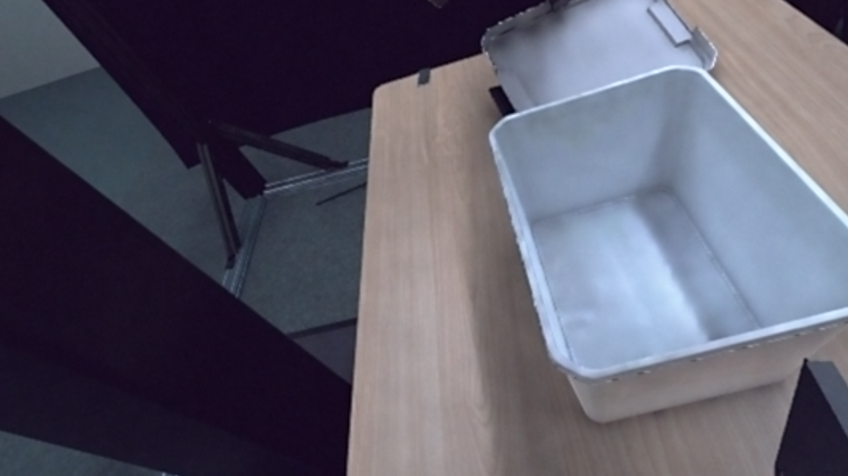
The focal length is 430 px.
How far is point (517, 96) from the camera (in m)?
0.536
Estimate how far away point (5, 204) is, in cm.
30.5
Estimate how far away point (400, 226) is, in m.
0.502
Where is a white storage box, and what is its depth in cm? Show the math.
Pixel: (753, 261)
Edge pixels: (653, 70), (745, 389)
Apparent size = sqrt((745 - 653)^2 + (389 - 70)^2) = 332 px
Real size: about 25.3 cm
Distance = focal length * real size / apparent size = 430 * 25.3 / 332 = 32.8 cm
